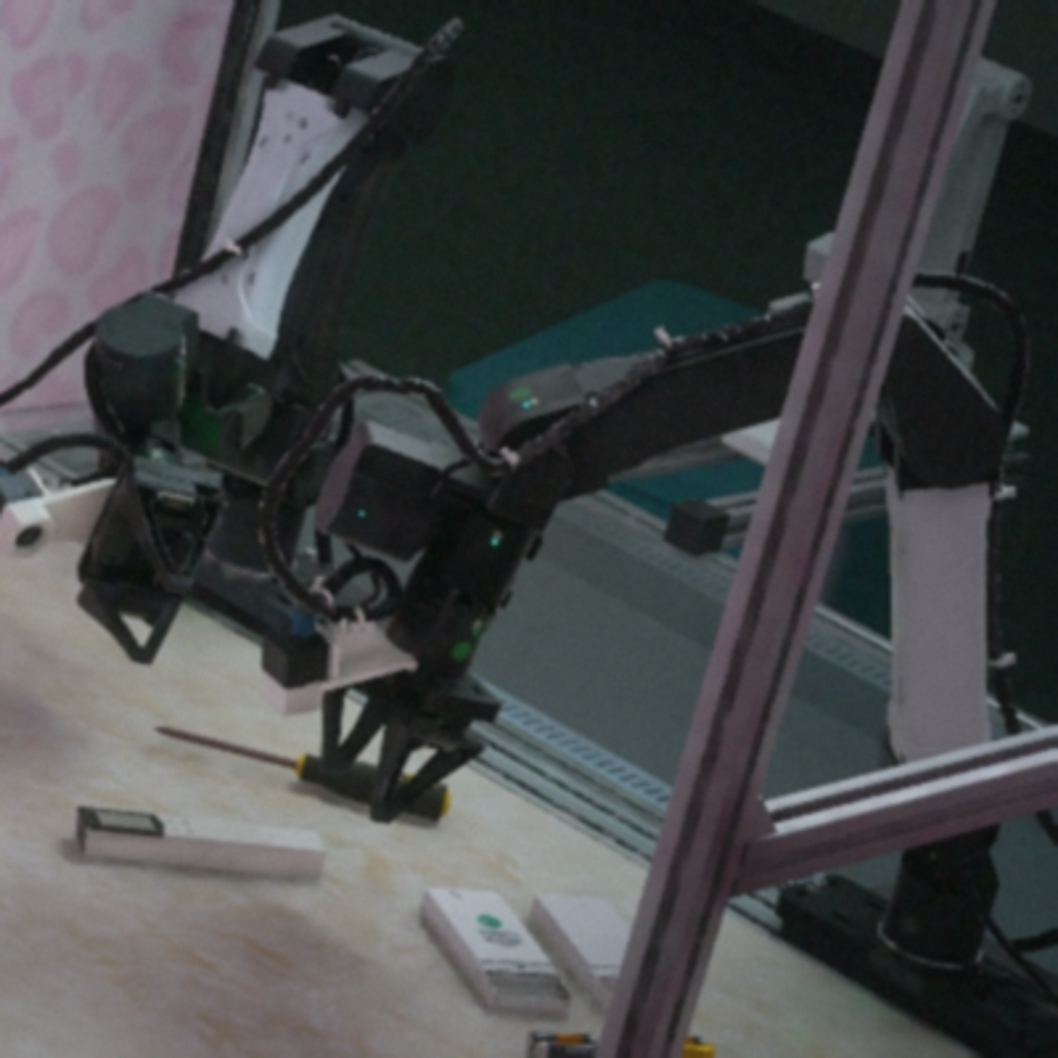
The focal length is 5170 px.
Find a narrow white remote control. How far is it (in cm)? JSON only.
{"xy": [144, 831], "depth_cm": 322.5}
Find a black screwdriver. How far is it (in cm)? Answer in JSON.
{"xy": [361, 784], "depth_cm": 338.3}
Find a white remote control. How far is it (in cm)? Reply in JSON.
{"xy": [480, 929], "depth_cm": 321.5}
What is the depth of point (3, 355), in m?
3.904
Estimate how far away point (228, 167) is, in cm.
400.8
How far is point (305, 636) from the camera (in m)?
3.133
